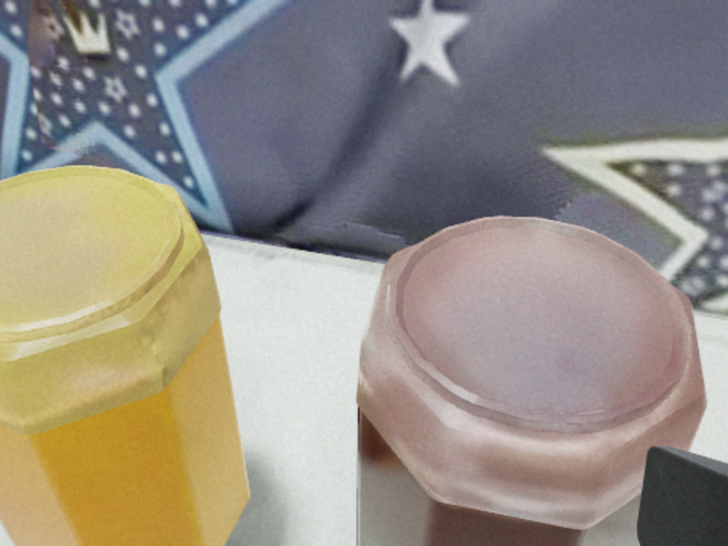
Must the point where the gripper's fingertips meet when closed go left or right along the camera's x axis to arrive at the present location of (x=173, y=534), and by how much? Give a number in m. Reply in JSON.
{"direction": "left", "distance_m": 0.045}

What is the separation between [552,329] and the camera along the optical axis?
0.486ft

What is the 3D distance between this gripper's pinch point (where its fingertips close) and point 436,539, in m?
0.06

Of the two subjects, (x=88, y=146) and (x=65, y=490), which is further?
(x=88, y=146)

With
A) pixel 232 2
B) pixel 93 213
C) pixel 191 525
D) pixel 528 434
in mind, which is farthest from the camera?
pixel 232 2

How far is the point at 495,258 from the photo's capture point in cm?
16.5

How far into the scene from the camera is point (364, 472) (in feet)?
0.57

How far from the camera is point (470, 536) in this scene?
0.493 ft

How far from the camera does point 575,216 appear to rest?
0.30 meters

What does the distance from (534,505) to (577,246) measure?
60 mm

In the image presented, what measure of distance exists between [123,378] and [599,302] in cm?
10.1

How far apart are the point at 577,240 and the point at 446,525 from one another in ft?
0.23

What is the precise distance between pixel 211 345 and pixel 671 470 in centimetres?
11.9

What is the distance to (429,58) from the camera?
0.27m

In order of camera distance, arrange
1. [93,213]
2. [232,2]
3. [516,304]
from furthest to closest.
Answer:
[232,2]
[93,213]
[516,304]

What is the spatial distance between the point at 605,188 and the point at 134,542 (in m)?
0.21

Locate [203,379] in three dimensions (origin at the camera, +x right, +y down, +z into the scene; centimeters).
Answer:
(-4.0, 2.7, 18.4)

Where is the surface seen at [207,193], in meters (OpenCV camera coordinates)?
(-0.071, -0.036, 0.336)

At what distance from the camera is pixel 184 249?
0.552 ft

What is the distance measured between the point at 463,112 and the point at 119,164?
0.531 ft

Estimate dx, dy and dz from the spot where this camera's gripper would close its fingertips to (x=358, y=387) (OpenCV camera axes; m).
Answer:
(0.005, -0.005, 0.058)

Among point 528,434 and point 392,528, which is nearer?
point 528,434

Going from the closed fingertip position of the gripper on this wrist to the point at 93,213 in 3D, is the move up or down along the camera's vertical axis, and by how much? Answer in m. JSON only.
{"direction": "up", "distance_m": 0.043}

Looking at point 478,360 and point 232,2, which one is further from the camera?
point 232,2

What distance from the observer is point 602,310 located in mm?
152

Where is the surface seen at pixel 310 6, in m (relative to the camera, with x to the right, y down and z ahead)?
(-0.020, -0.099, 0.277)

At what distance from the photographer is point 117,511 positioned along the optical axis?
18.3cm
